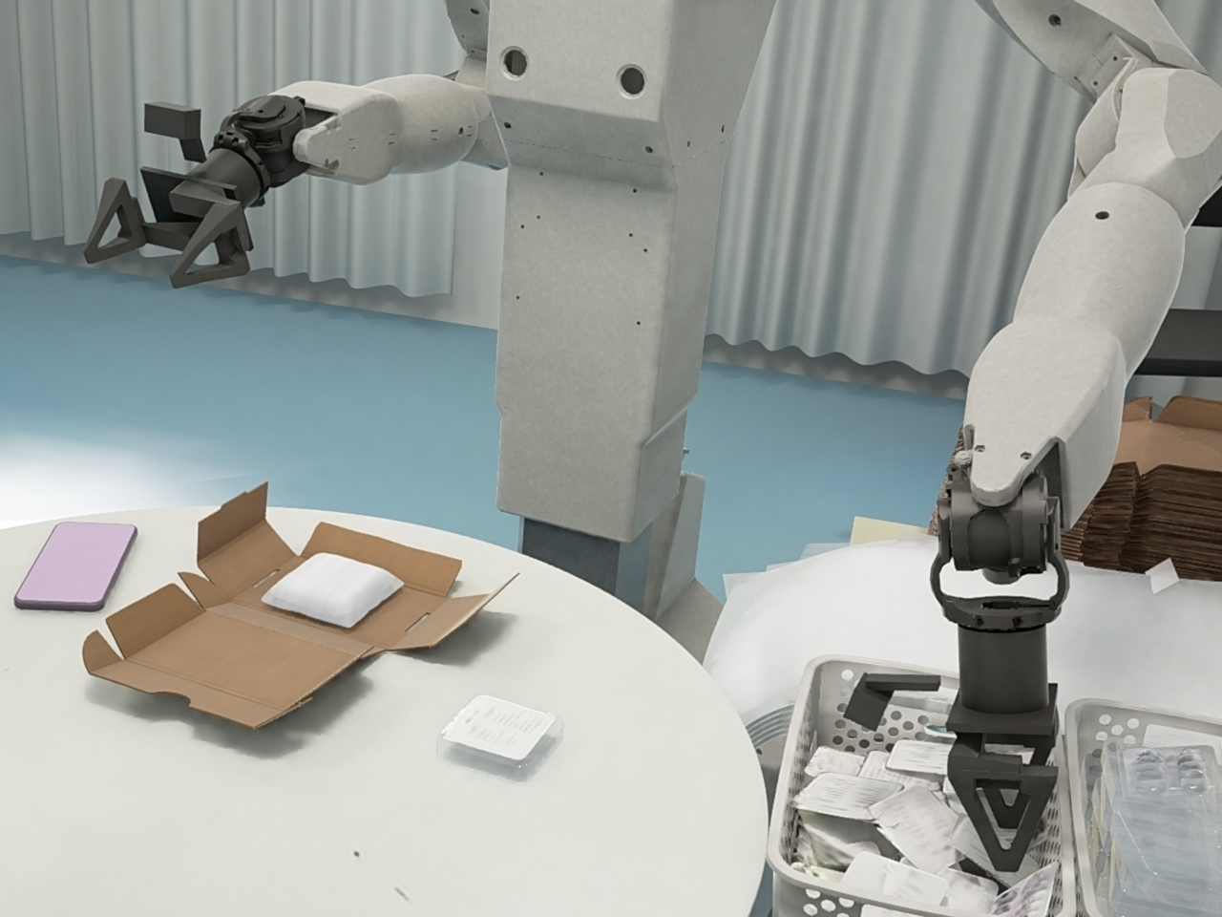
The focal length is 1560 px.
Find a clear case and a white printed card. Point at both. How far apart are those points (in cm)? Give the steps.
Clear case: at (1179, 855), depth ≈ 92.5 cm
White printed card: at (498, 735), depth ≈ 110.1 cm
Gap in the image plane ≈ 41.8 cm
Depth gap = 110.1 − 92.5 = 17.6 cm
Straight-line distance = √(gap in the image plane² + depth gap²) = √(41.8² + 17.6²) = 45.4 cm
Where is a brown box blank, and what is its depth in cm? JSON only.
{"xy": [203, 643], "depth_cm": 118.9}
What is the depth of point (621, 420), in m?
1.631
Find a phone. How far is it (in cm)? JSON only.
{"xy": [61, 582], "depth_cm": 127.2}
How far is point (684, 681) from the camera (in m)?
1.228
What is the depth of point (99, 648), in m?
1.138
